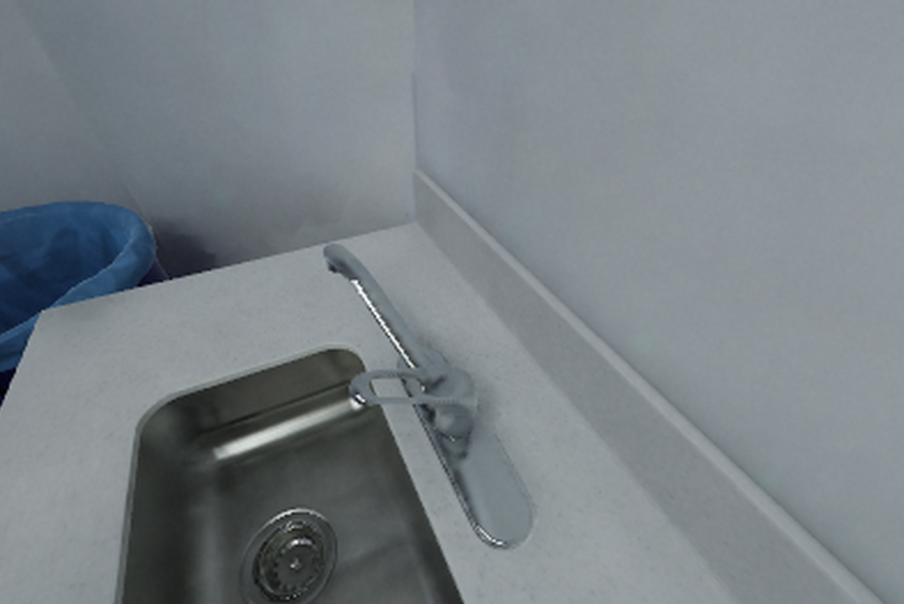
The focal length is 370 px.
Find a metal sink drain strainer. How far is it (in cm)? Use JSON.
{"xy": [287, 550], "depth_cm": 49.7}
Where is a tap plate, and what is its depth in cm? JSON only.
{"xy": [489, 510], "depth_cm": 34.7}
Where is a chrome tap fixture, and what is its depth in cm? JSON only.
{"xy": [453, 393], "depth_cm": 32.8}
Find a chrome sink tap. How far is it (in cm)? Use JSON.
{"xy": [377, 304], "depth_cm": 39.2}
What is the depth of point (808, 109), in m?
0.187
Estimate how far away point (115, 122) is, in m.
0.862
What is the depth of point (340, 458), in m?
0.554
